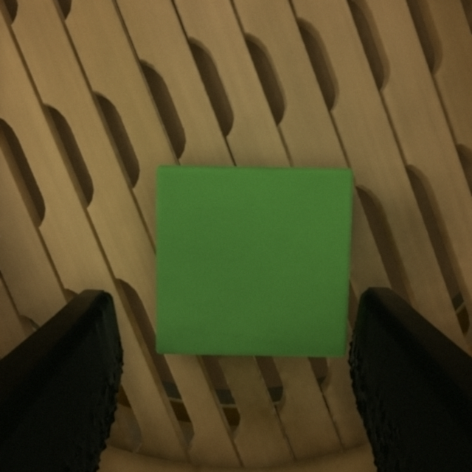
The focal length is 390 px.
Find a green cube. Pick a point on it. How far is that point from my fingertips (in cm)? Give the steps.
Where the fingertips would meet: pixel (237, 319), depth: about 8.3 cm
Green cube: pixel (273, 290), depth: about 6.7 cm
Ahead = object depth - fingertip depth = 6.7 - 8.3 = -1.6 cm
Right of the fingertips: about 0.6 cm
Down from the fingertips: about -0.8 cm
Total distance = sqrt(ahead^2 + right^2 + down^2) = sqrt((-1.6)^2 + 0.6^2 + (-0.8)^2) = 1.9 cm
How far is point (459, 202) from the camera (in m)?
0.100
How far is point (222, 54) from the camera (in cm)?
9.7
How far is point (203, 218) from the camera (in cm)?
6.6
